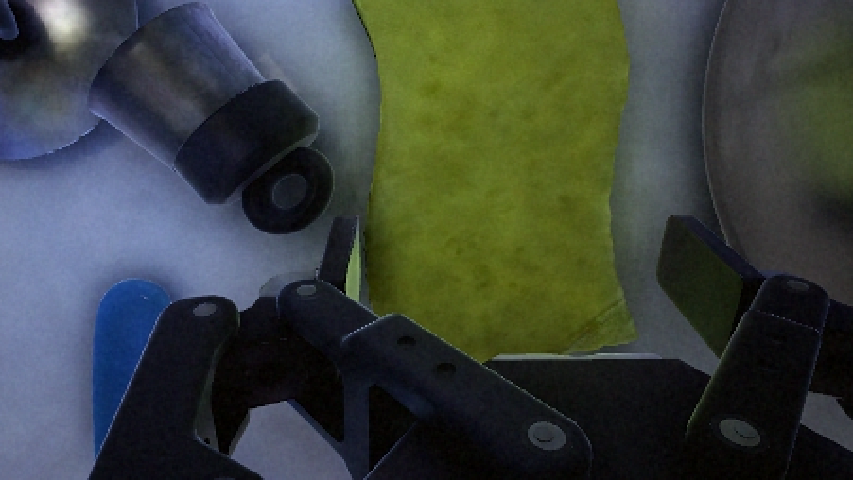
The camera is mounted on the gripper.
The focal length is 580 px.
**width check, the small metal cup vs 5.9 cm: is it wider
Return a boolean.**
false

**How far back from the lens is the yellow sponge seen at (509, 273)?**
15.9 cm

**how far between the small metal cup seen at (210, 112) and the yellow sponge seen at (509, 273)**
8.9 cm

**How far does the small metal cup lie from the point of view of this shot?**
14.3 cm

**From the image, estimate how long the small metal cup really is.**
6.3 cm

